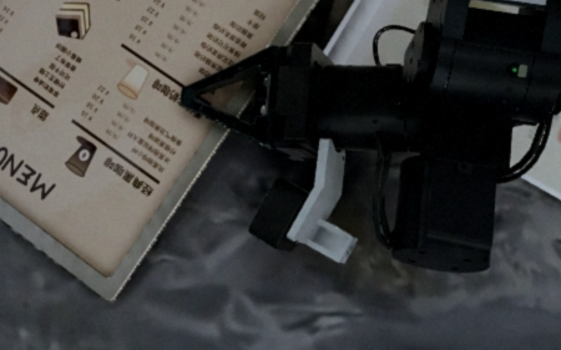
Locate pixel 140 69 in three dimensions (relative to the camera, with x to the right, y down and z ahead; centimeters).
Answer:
(-10.2, -7.7, 59.4)

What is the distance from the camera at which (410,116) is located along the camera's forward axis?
0.53 m

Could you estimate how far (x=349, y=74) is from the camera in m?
0.54

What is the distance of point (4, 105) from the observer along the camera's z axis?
60.3 cm

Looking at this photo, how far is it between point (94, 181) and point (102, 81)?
0.241 feet

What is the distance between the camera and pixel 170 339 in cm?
59.1

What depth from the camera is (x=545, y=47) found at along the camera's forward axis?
445 millimetres

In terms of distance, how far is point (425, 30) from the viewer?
459mm

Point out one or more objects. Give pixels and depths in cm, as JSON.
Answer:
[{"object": "menu stand", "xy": [109, 170], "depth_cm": 59.5}]

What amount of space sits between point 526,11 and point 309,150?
0.519ft

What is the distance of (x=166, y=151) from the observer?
59.1 cm

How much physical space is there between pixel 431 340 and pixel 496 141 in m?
0.18

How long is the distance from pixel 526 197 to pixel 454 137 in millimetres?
171

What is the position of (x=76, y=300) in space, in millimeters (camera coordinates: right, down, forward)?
(-147, 90, 593)

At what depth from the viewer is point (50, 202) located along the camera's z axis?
59.8 cm
